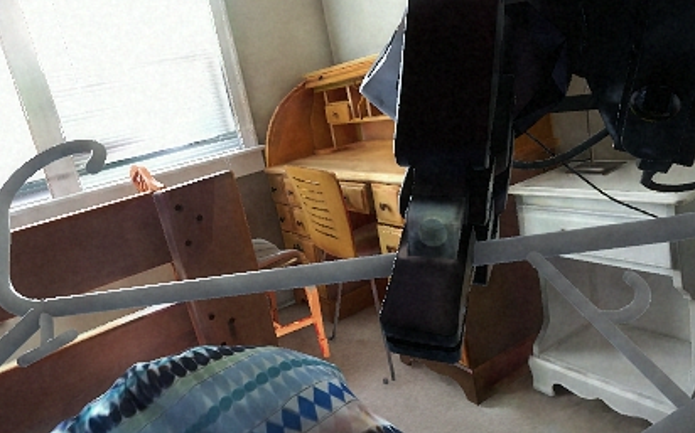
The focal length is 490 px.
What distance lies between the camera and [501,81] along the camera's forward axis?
18.1 centimetres

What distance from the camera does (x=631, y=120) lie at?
0.251 meters

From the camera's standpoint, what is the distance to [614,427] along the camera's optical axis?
147.8cm

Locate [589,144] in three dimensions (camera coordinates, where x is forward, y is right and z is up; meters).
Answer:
(0.291, 0.138, 0.043)

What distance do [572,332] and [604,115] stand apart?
5.466 feet

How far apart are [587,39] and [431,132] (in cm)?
14.2

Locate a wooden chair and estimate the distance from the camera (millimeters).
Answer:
(317, 320), 2050 millimeters

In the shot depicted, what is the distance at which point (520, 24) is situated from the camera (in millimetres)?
191

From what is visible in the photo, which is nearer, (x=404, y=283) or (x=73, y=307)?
(x=404, y=283)

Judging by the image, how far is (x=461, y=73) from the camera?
141 mm

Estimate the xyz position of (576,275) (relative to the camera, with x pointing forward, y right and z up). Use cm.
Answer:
(171.2, 76.1, -19.4)

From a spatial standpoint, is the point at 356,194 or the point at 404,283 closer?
the point at 404,283

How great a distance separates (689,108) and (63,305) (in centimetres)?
27.7

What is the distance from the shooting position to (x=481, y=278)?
0.181 metres

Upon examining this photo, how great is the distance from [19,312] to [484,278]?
0.567ft

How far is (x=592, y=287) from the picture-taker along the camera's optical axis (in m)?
1.775

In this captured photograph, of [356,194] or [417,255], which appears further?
[356,194]

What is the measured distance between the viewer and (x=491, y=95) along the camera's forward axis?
14.0cm
